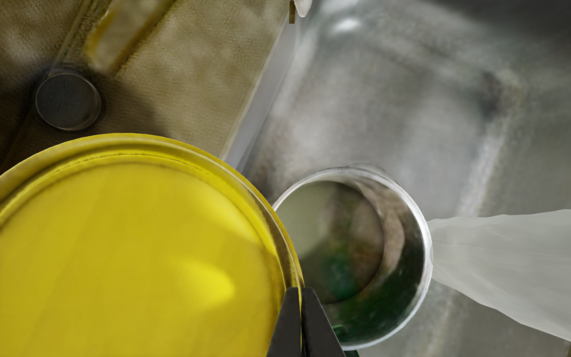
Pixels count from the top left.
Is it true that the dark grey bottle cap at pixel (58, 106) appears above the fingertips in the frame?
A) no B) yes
B
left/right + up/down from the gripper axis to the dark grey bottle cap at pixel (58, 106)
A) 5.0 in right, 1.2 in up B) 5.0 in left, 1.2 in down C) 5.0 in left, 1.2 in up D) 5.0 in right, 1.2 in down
C
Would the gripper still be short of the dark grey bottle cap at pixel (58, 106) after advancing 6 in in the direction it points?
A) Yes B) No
B
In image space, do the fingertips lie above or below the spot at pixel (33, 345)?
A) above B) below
A
